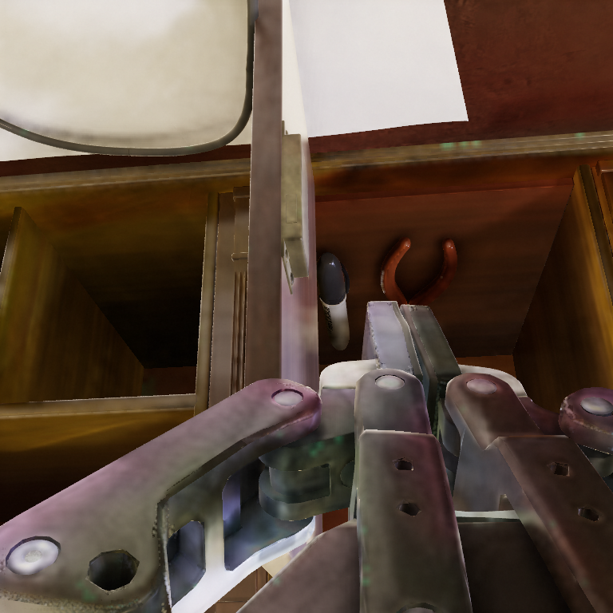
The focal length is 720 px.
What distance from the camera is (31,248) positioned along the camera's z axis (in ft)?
1.426

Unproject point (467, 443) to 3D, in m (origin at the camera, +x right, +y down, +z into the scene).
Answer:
(0.026, 0.022, 0.117)

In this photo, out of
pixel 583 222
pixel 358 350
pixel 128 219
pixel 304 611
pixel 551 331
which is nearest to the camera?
pixel 304 611

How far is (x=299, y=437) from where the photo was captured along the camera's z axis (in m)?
0.116

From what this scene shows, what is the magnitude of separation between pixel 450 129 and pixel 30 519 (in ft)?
1.093

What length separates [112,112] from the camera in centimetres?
36.3

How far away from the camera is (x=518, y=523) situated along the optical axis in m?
0.097

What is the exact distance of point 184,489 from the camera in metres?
0.099

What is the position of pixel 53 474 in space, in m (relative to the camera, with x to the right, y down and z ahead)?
(-0.161, 0.107, 0.462)

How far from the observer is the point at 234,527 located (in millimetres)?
122

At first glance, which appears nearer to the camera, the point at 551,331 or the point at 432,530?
the point at 432,530

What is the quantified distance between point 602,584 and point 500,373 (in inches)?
2.66

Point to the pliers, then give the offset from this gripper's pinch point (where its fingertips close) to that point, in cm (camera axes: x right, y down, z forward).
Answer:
(447, 266), offset (6.9, -3.5, 29.2)

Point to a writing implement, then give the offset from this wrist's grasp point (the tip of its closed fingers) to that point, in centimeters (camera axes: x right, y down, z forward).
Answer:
(341, 341), offset (0.5, 1.7, 37.2)

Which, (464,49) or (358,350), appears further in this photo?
(358,350)

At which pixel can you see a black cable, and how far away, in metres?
(17, 131), 0.364 metres

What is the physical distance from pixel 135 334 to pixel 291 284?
370 mm

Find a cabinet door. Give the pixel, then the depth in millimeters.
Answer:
[288,298], 231 millimeters

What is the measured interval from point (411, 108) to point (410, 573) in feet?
1.036

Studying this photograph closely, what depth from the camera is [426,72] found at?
0.343 meters

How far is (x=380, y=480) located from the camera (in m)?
0.094
